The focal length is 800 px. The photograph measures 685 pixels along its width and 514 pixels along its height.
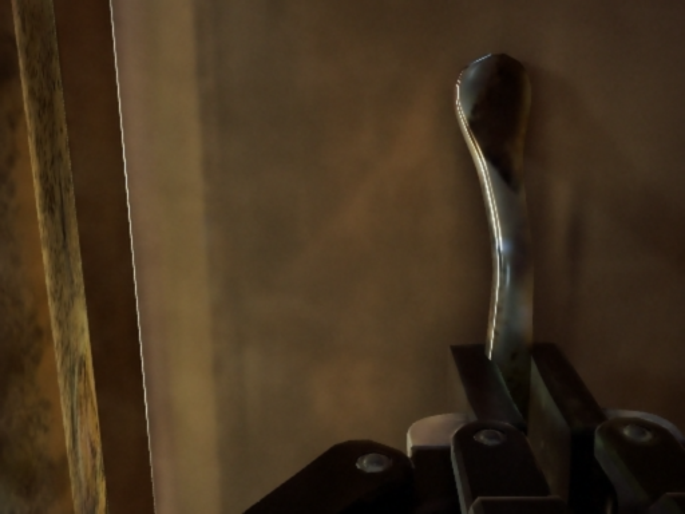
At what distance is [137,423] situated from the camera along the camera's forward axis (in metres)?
0.233

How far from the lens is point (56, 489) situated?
19.2cm

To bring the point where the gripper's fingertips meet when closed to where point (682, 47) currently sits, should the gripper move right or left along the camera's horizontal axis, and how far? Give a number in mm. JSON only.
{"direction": "right", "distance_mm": 39}

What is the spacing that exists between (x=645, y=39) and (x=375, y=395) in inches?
3.75

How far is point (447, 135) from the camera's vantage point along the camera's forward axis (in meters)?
0.163

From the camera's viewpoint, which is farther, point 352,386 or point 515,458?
point 352,386

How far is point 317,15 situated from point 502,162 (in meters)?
0.045

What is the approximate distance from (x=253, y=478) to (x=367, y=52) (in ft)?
0.312

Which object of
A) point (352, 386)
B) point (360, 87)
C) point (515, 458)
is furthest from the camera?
point (352, 386)

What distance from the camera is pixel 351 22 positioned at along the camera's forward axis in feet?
0.497

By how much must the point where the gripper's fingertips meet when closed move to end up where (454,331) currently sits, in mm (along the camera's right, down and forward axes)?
(-8, -11, 12)

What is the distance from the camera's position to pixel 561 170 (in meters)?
0.172

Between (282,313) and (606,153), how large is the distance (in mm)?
78

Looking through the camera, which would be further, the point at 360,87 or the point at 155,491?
the point at 155,491

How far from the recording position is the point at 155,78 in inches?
5.89

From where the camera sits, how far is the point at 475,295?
176 mm

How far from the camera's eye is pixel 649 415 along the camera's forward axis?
0.449ft

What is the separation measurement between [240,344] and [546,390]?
0.063m

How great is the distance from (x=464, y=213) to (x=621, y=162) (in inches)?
1.46

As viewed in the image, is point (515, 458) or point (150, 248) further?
point (150, 248)

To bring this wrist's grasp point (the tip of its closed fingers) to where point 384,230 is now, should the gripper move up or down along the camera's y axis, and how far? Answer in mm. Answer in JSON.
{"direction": "up", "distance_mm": 33}

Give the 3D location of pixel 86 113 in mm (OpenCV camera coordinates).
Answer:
(-65, -37, 203)

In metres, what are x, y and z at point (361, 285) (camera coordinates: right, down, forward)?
(0.004, 0.006, 0.169)

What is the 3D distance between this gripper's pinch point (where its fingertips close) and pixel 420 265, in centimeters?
3.1

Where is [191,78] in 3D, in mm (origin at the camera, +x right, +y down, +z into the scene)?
(-28, -33, 148)

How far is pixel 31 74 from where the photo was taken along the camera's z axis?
38.4cm

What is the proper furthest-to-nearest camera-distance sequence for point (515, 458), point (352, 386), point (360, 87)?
point (352, 386) > point (360, 87) > point (515, 458)
